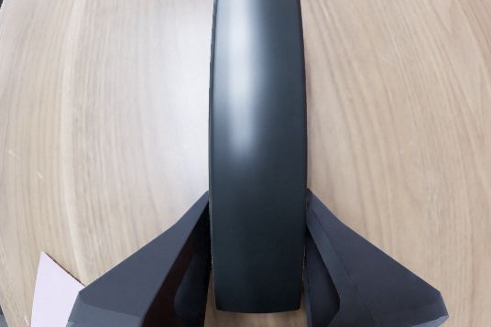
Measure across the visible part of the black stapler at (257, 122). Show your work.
True size ~ 3.0 cm
Edge pixels: (203, 122), (306, 122)
Apparent size = 306 - 203 = 103 px
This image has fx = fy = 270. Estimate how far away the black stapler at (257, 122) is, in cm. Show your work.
Depth = focal length * true size / apparent size = 270 * 3.0 / 103 = 7.9 cm
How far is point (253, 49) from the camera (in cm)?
7.5
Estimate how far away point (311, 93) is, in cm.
13.1
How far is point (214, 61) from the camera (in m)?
0.076
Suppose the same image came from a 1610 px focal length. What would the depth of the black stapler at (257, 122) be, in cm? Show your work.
Depth = focal length * true size / apparent size = 1610 * 3.0 / 103 = 46.9 cm
